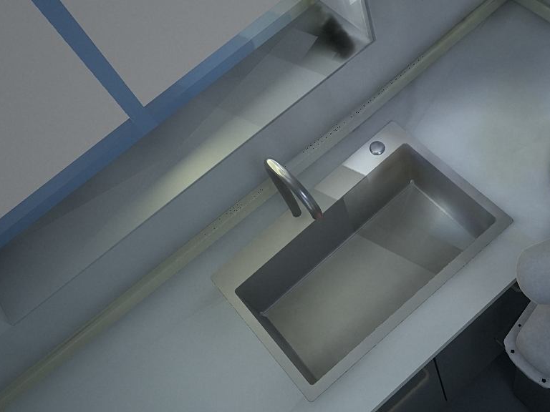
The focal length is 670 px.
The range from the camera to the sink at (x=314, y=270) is 1.8 metres.
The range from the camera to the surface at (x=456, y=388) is 2.0 metres.
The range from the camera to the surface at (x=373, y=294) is 1.7 metres.
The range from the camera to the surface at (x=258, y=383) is 1.5 metres.
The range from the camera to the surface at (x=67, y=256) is 1.5 metres.
